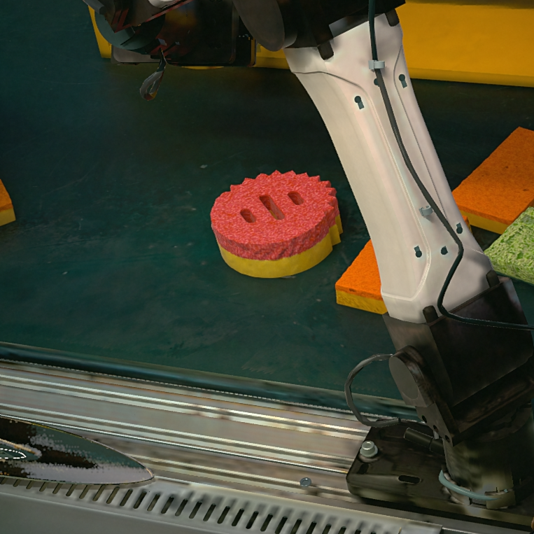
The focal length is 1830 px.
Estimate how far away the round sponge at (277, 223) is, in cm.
151.0
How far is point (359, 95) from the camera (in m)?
1.142
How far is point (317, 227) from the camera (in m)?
1.487
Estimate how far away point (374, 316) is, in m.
1.441
